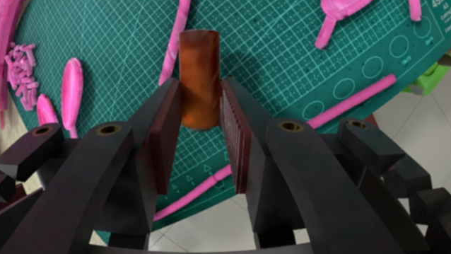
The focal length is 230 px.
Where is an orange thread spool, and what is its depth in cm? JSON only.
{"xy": [196, 92], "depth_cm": 11.5}
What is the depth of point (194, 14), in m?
0.14
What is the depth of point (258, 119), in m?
0.06
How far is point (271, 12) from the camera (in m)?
0.13
